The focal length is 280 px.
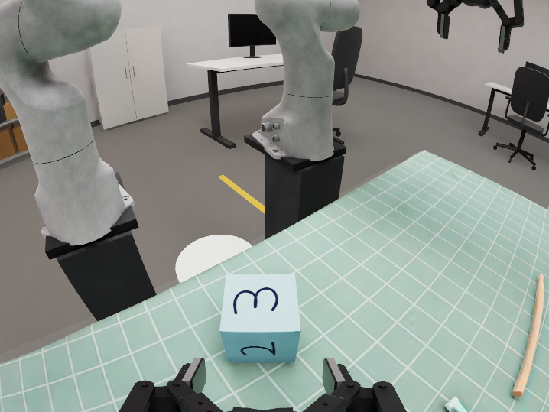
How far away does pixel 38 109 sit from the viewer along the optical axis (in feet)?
0.861

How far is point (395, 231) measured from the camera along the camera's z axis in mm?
436

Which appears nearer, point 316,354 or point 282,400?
point 282,400

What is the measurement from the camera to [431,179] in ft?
1.906

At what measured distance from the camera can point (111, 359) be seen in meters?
0.246

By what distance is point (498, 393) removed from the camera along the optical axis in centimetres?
19.8

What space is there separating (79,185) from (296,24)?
45.5 cm

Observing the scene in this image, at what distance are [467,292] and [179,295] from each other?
1.278 ft

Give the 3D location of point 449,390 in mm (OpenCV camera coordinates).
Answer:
(185, 199, 217)

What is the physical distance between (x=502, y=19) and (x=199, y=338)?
54.4 centimetres

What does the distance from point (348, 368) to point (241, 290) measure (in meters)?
0.140

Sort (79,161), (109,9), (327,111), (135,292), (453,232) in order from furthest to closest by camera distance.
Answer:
(327,111) > (135,292) > (453,232) > (79,161) > (109,9)

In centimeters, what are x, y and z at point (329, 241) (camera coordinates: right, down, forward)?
(8.3, 5.3, 42.0)

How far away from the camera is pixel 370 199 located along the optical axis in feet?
1.679

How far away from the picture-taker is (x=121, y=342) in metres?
0.266

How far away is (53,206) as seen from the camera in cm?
34.2

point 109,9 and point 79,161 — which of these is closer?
point 109,9
